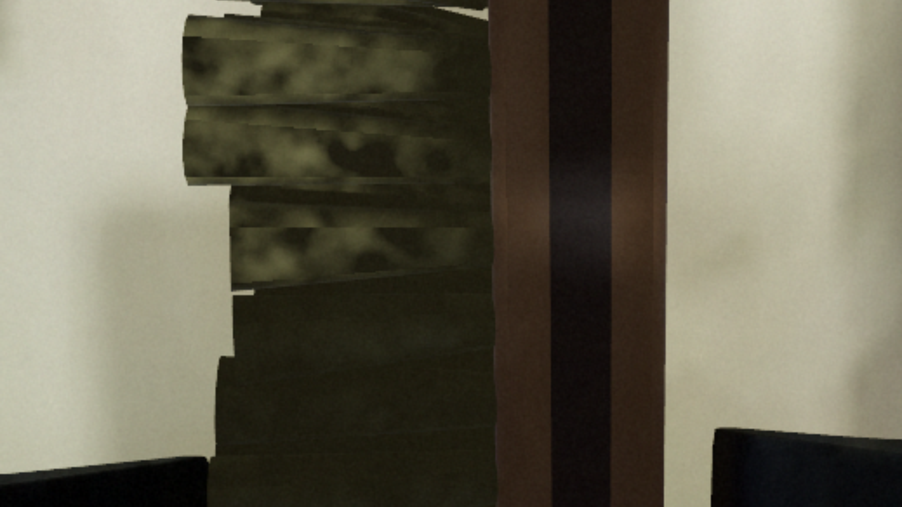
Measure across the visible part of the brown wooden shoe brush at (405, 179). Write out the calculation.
Actual size ≈ 3.9 cm
Opposite edges: (186, 179), (666, 179)
Size in the image = 666 - 186 = 480 px
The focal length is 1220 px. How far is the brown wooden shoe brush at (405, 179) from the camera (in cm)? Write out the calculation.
Distance from the camera = focal length × actual size / size in the image = 1220 × 3.9 / 480 = 9.9 cm
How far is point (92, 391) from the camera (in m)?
0.14
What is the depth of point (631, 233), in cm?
9.9
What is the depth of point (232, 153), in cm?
9.9
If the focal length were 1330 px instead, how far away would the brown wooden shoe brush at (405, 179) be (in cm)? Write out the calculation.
Distance from the camera = focal length × actual size / size in the image = 1330 × 3.9 / 480 = 10.8 cm
